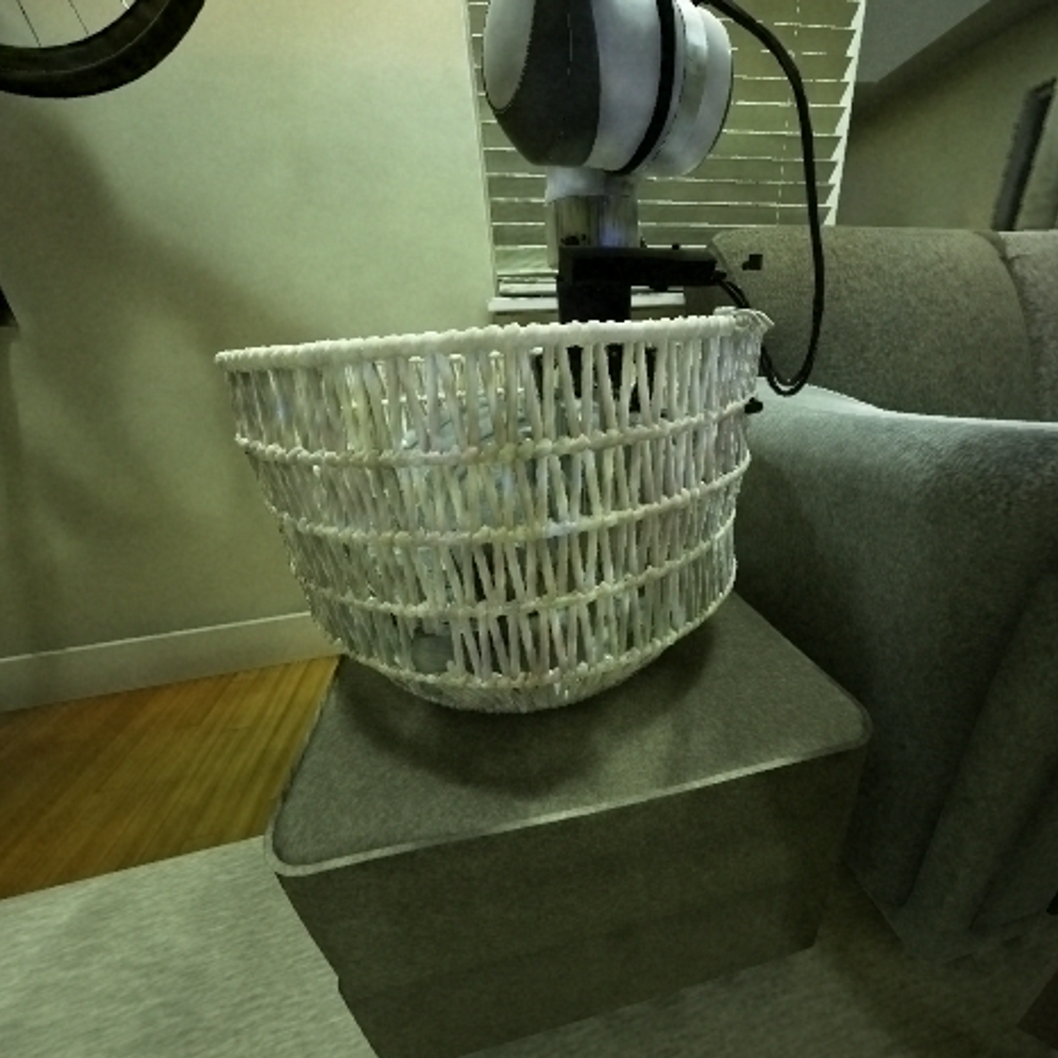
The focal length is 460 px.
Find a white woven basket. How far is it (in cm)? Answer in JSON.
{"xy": [287, 471], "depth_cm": 32.4}
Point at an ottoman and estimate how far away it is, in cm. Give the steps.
Pixel: (655, 818)
Edges: (284, 891), (869, 714)
Size in pixels = √((869 − 284)² + (891 − 714)²) = 611 px
True size ≈ 47.1 cm
Depth = focal length × true size ÷ size in pixels = 460 × 47.1 ÷ 611 = 35.5 cm
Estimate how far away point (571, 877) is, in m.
0.362
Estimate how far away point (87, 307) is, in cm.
86.0
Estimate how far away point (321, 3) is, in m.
0.783
